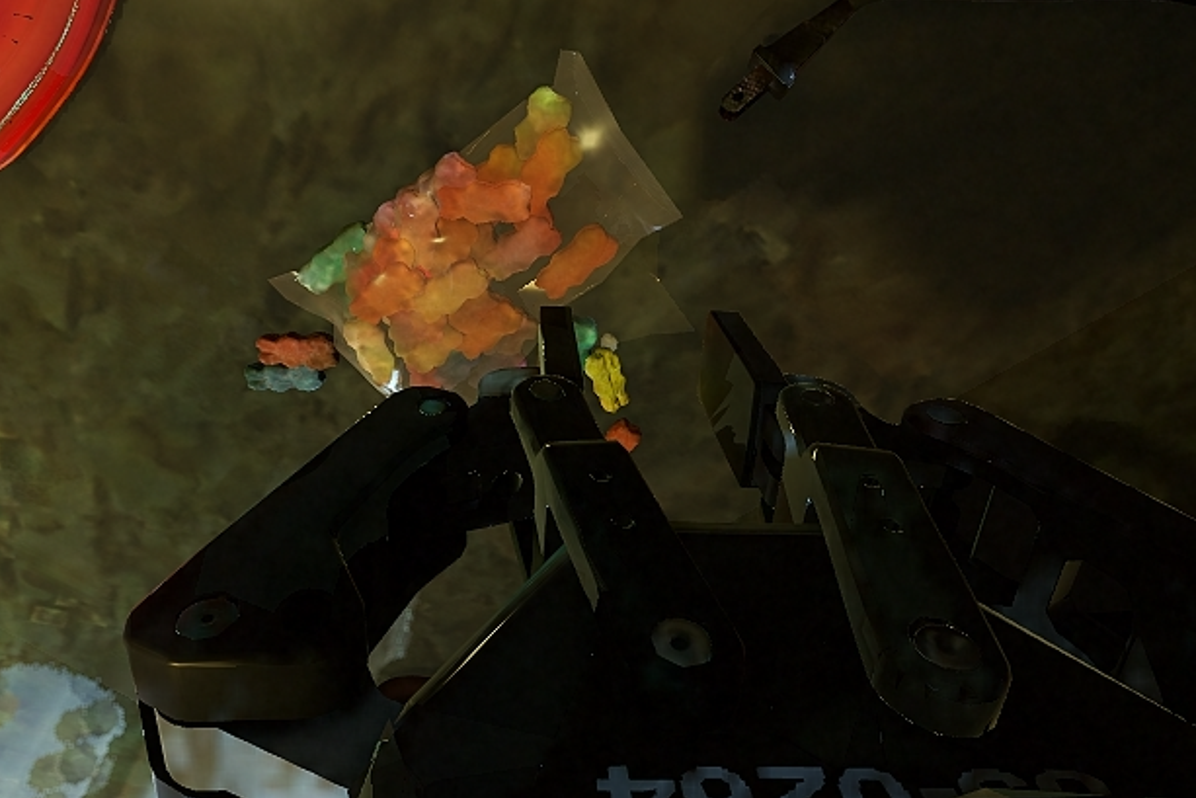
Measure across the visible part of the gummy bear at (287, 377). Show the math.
Real span ≈ 3.2 cm
Endpoints: (244, 374), (323, 381)
Span in the image = √((323 - 244)² + (381 - 374)²) = 79 px
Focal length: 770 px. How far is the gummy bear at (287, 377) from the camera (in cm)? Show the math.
Depth = focal length × real span / span in the image = 770 × 3.2 / 79 = 31.2 cm
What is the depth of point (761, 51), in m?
0.22
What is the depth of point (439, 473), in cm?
11.7
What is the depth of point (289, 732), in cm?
7.6
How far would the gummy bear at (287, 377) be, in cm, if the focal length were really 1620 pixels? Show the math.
Depth = focal length × real span / span in the image = 1620 × 3.2 / 79 = 65.6 cm
